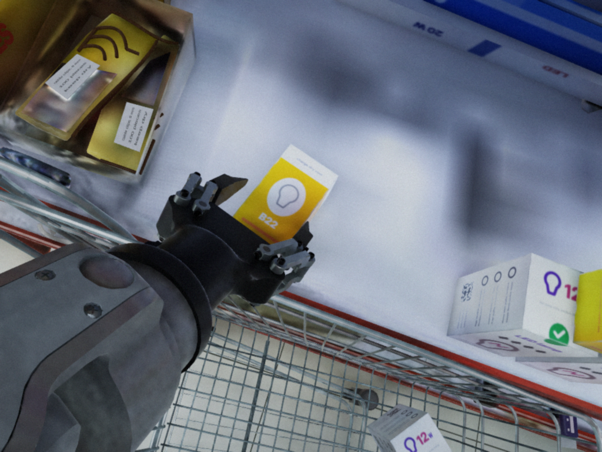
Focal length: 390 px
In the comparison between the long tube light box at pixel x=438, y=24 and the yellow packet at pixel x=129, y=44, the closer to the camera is the yellow packet.
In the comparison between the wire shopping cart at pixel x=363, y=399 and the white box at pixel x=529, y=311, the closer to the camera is the white box.
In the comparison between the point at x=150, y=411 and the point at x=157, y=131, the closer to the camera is the point at x=150, y=411.
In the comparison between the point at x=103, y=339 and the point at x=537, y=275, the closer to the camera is the point at x=103, y=339.
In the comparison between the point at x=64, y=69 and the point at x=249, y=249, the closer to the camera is the point at x=249, y=249.
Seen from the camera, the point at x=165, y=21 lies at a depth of 43.2 cm.
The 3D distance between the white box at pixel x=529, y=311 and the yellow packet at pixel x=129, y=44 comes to 46.7 cm.
